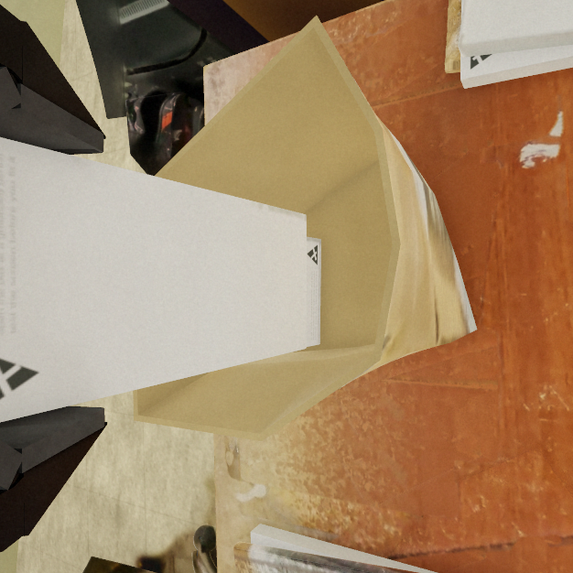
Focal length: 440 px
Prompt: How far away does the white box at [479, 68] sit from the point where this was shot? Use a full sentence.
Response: The white box at [479, 68] appears at a camera distance of 27.1 cm.

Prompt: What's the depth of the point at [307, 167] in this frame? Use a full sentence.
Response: From the look of it, the point at [307, 167] is 29.1 cm from the camera.

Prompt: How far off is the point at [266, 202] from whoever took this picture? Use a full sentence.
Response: The image puts the point at [266, 202] at a depth of 31.4 cm.

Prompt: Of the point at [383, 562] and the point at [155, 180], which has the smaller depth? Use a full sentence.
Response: Weighing the point at [383, 562] against the point at [155, 180] for camera distance, the nearer is the point at [155, 180].

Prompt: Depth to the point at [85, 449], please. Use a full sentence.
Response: The camera is separated from the point at [85, 449] by 13.4 cm.

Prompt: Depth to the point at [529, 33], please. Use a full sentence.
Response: Measured from the camera, the point at [529, 33] is 24.4 cm away.

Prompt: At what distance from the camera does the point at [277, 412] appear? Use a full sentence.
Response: Looking through the camera, the point at [277, 412] is about 22.8 cm away.

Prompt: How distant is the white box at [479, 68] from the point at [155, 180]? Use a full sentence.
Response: A straight line from the point at [155, 180] to the white box at [479, 68] would be 21.8 cm long.

